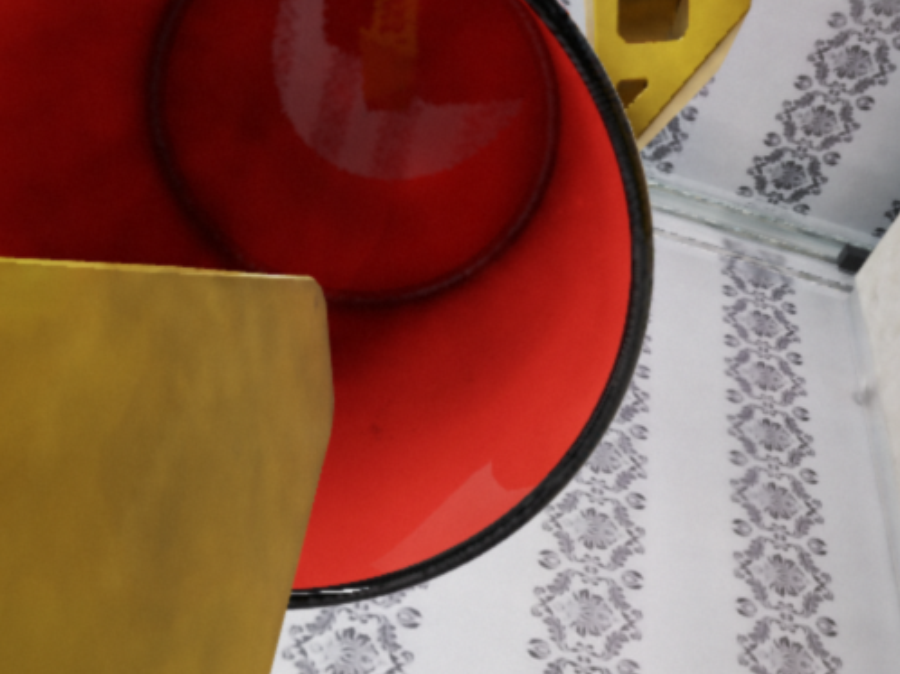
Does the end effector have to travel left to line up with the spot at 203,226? yes
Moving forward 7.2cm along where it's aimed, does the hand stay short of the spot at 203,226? yes
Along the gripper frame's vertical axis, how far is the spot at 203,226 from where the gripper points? down: 1.7cm
